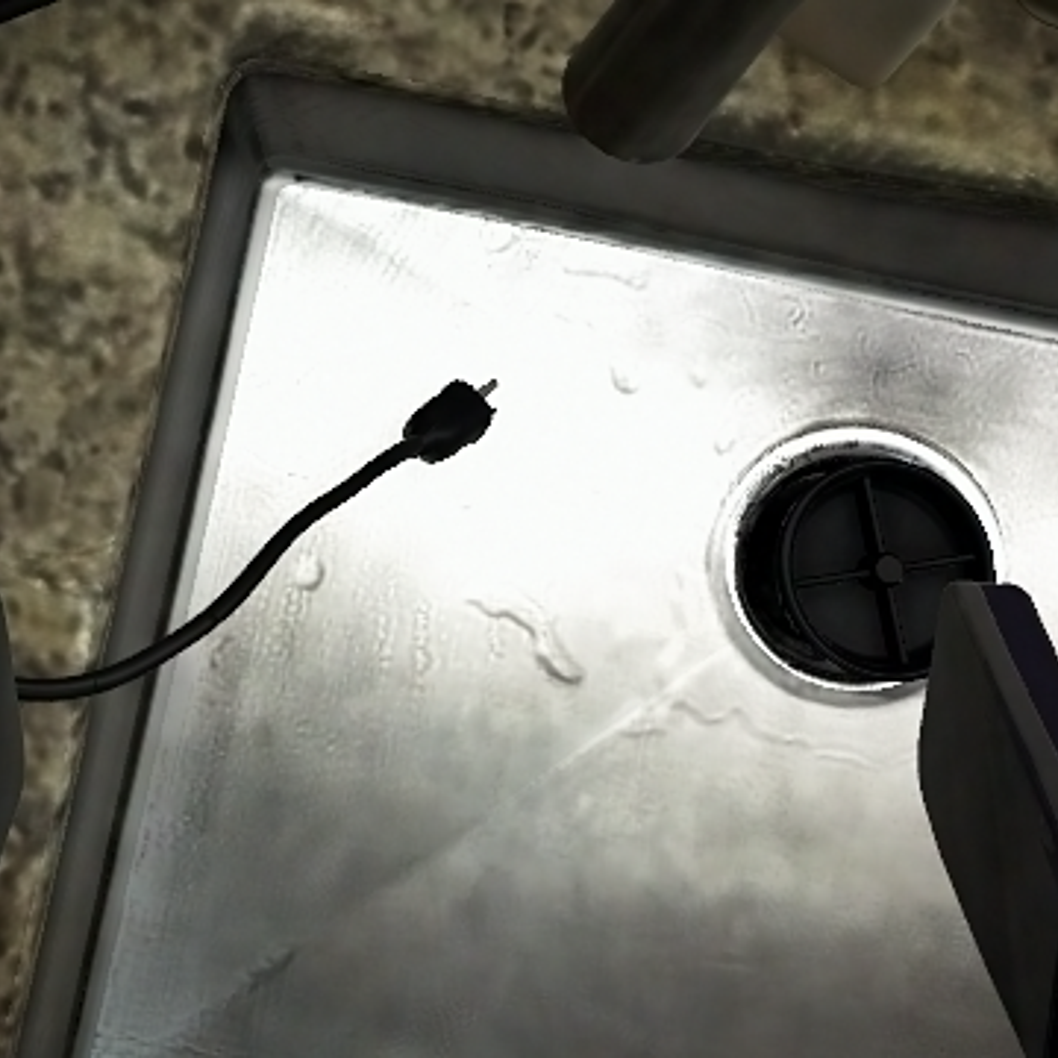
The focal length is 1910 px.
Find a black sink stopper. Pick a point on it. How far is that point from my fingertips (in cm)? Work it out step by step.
Where the fingertips would meet: at (466, 602), depth ≈ 17.7 cm
Black sink stopper: at (909, 533), depth ≈ 73.9 cm
Ahead = object depth - fingertip depth = 73.9 - 17.7 = 56.2 cm
Right of the fingertips ≈ 18.6 cm
Down from the fingertips ≈ -0.5 cm
Total distance = √(ahead² + right² + down²) = √(56.2² + 18.6² + (-0.5)²) = 59.2 cm
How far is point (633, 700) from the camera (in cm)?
74.9
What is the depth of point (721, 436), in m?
0.75
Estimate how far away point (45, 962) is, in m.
0.64
